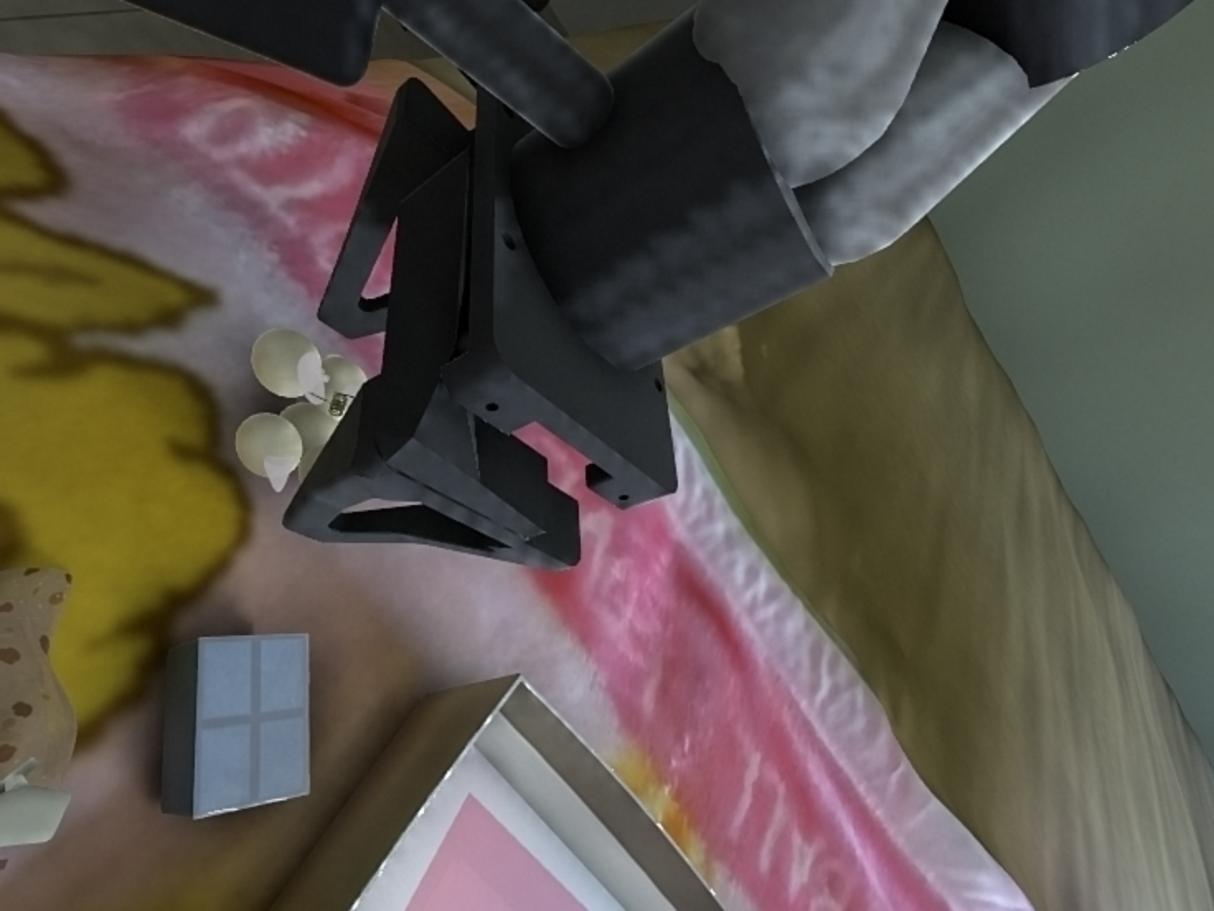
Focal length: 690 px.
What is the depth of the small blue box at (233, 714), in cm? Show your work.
True span ≈ 4.0 cm
Edge pixels: (233, 635), (235, 809)
Span in the image = √((235 - 233)² + (809 - 635)²) = 174 px
Depth = focal length · true span / span in the image = 690 · 4.0 / 174 = 15.9 cm
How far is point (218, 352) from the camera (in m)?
0.219
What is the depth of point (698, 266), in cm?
12.7
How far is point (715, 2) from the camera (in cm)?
11.2
